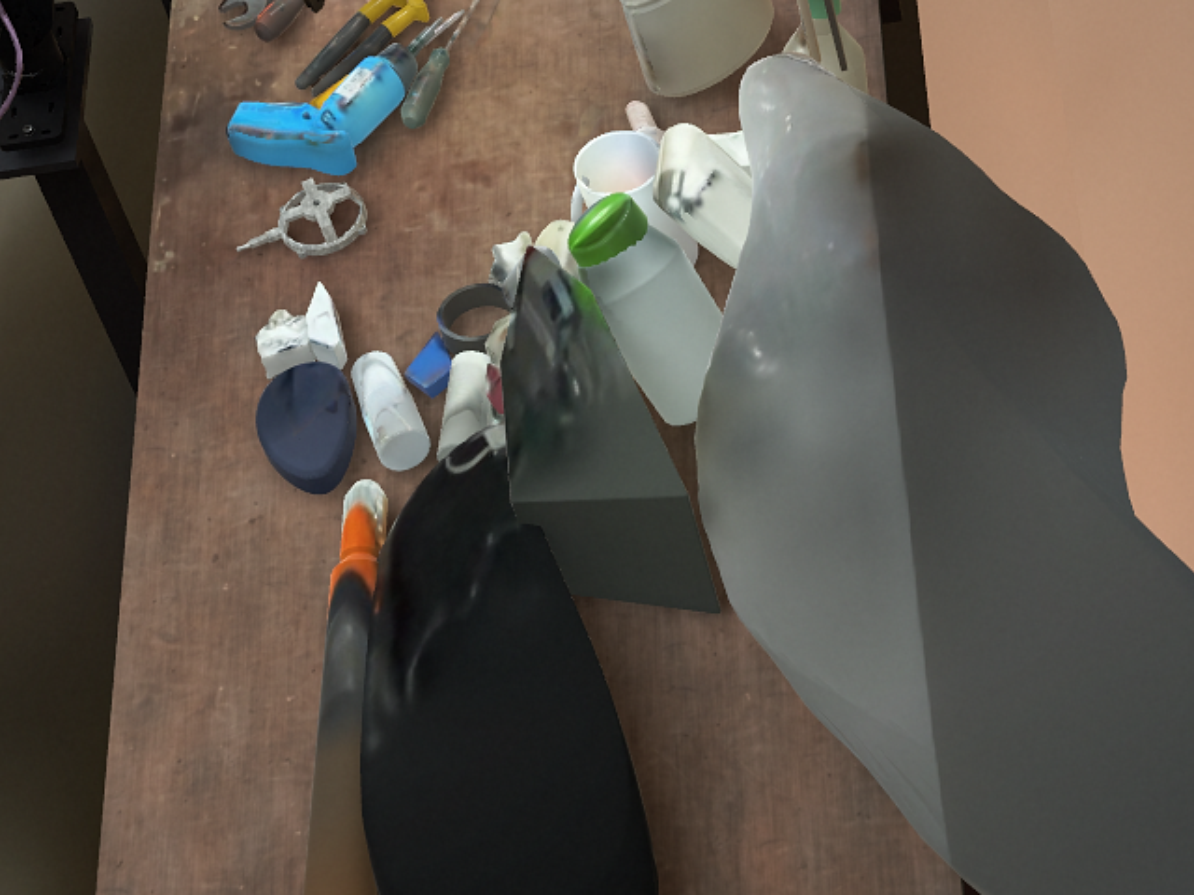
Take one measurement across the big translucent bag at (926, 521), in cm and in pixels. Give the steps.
Actual size ≈ 35.3 cm
Opposite edges: (736, 613), (1120, 429)
Size in the image = √((1120 − 736)² + (613 − 429)²) = 426 px
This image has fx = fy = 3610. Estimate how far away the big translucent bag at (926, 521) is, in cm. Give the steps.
Distance from the camera = focal length × actual size / size in the image = 3610 × 35.3 / 426 = 299.1 cm
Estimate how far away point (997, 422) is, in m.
2.91
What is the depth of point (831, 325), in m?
3.05
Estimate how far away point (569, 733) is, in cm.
300.6
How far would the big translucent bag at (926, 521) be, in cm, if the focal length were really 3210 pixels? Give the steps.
Distance from the camera = focal length × actual size / size in the image = 3210 × 35.3 / 426 = 266.0 cm
